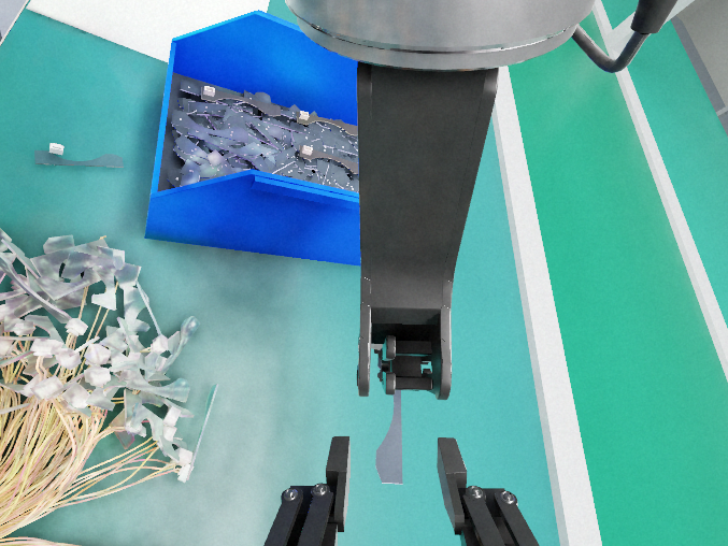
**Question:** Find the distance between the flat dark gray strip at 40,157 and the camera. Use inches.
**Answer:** 9.7 in

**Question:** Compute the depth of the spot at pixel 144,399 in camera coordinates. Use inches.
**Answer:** 8.6 in

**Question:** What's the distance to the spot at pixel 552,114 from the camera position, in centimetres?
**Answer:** 61.8 cm

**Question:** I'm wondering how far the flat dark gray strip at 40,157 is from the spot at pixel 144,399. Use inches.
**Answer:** 6.4 in

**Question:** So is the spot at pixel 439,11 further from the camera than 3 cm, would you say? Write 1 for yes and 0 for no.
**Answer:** 1

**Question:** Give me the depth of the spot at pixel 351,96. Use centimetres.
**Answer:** 32.1 cm

